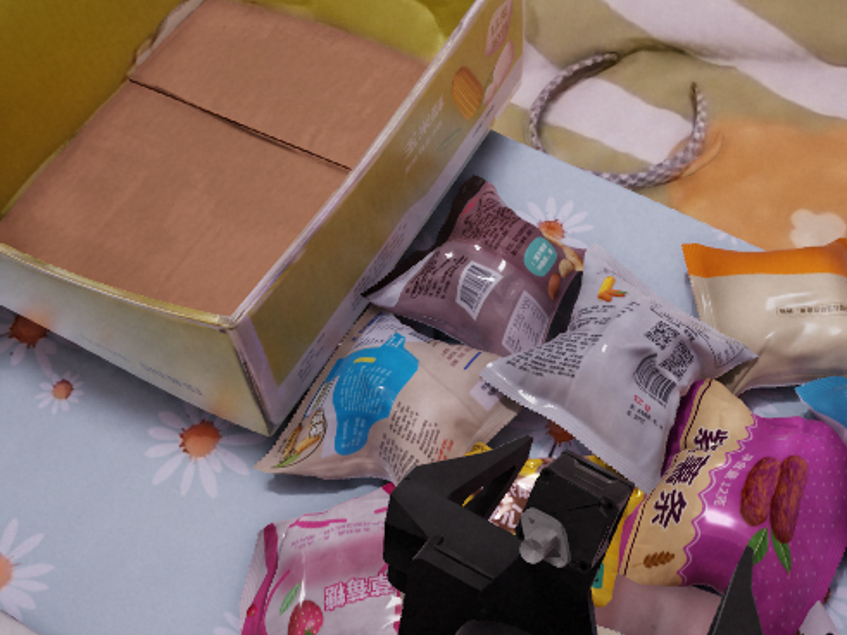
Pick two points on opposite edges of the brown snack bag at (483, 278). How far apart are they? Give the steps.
Real size ≈ 7.9 cm
Edge pixels: (446, 332), (524, 220)
Size in the image = √((524 - 446)² + (332 - 220)²) = 136 px
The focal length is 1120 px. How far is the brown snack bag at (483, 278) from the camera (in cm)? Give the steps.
Distance = focal length × real size / size in the image = 1120 × 7.9 / 136 = 65.1 cm
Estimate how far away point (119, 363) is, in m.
0.640
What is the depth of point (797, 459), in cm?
57.3
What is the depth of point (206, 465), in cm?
62.7
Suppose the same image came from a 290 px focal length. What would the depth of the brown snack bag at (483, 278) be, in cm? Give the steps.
Distance = focal length × real size / size in the image = 290 × 7.9 / 136 = 16.8 cm
